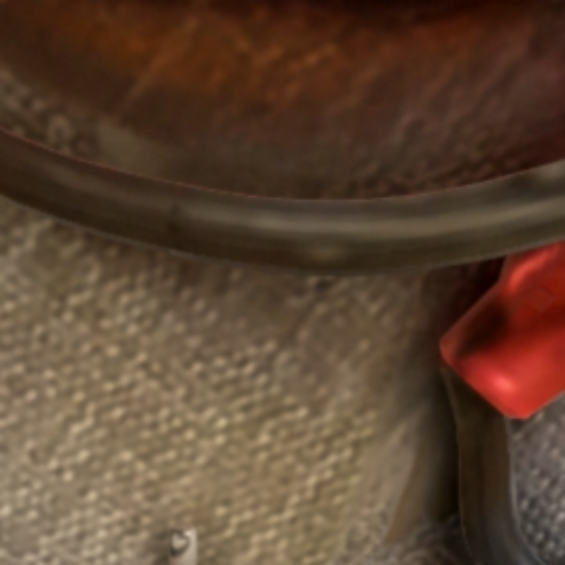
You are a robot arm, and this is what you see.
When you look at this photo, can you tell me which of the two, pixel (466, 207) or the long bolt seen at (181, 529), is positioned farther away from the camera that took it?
the long bolt seen at (181, 529)

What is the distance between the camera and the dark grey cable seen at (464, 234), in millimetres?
47 millimeters

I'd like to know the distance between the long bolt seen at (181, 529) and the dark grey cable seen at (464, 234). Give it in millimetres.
52 millimeters

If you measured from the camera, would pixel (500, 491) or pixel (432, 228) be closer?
pixel (432, 228)

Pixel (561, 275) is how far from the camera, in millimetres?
63 millimeters

